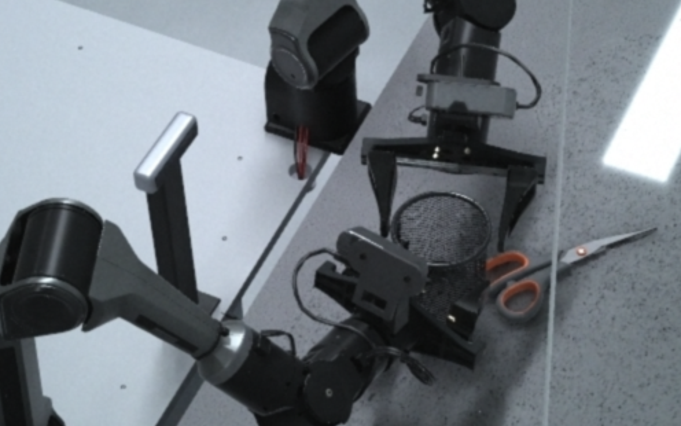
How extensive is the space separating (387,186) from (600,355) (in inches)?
10.16

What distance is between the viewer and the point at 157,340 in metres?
2.243

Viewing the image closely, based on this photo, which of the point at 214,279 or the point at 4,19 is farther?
the point at 4,19

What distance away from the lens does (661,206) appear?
2203 mm

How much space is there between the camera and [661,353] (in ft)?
6.839

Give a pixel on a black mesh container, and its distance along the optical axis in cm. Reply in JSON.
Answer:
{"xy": [464, 281], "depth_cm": 207.2}

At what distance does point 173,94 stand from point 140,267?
701mm

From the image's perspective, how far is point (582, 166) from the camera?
2241mm

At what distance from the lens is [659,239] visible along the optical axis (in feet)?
7.137

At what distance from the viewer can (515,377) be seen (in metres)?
2.073

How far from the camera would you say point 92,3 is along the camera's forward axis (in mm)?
3659

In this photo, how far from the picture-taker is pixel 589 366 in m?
2.078

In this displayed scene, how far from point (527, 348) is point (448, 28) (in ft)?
1.010

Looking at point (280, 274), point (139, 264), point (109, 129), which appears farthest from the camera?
point (109, 129)

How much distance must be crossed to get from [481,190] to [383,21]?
141.4 centimetres

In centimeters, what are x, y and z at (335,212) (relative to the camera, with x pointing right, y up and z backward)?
(-0.5, 0.1, -221.3)

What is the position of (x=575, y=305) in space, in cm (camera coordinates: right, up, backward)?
(22.3, -8.8, -212.5)
